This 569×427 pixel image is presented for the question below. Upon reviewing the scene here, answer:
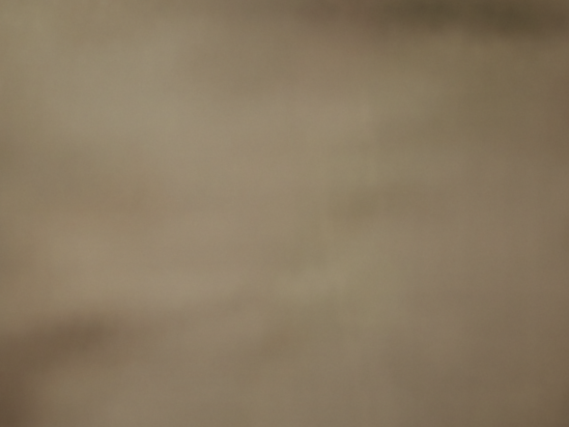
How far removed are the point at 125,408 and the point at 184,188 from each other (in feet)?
0.071

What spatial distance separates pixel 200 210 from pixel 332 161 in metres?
0.013

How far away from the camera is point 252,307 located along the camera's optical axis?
0.067 metres

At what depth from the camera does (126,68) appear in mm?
64

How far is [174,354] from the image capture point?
0.067 meters

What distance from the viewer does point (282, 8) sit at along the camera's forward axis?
6.3cm

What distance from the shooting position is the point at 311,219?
0.065 metres

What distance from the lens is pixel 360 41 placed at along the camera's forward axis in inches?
2.50

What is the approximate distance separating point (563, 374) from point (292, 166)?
0.031 meters

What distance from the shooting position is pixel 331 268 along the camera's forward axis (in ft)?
0.216

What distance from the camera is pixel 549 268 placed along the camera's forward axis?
65 millimetres

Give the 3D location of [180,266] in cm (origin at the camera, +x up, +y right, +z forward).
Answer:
(-0.5, -1.0, 6.6)

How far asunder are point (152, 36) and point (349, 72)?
1.8 centimetres

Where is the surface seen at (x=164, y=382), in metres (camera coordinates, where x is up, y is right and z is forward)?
(-0.016, -0.011, 0.068)

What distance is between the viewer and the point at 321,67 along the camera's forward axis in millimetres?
64

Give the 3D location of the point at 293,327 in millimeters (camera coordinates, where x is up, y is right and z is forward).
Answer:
(-11, 1, 67)
